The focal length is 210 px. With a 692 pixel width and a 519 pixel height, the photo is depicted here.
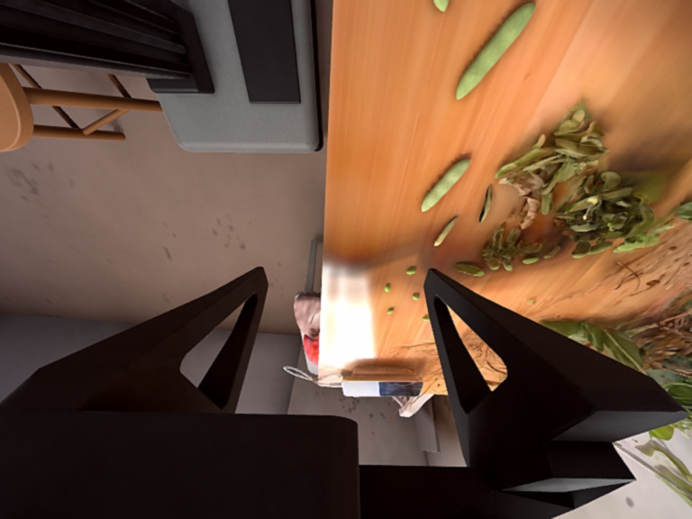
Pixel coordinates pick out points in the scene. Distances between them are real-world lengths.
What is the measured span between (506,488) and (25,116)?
36.00 inches

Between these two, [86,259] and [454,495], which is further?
[86,259]

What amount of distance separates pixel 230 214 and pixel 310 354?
0.766 meters

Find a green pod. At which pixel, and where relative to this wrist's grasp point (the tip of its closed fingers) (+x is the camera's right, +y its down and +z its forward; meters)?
[441, 188], offset (0.086, -0.072, 0.070)

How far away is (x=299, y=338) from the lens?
164.2 centimetres

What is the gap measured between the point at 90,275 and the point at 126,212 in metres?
0.660

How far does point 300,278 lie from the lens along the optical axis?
1.289m

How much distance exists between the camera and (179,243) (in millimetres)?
1152

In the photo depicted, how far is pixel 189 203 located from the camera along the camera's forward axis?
1.008 metres

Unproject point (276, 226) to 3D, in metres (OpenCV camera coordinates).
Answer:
(-0.356, -0.168, 1.074)

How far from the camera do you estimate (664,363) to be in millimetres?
369

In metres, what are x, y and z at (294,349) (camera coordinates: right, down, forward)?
(-0.386, 0.669, 1.569)

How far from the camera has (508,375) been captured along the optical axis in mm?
60

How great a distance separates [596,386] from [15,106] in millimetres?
896

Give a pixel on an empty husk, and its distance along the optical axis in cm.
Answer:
(532, 157), 16.6 cm

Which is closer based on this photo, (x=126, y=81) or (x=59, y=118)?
(x=126, y=81)

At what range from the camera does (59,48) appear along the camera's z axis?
0.277m

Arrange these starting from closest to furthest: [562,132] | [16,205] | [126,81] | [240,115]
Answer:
[562,132], [240,115], [126,81], [16,205]

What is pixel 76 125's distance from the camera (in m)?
0.692
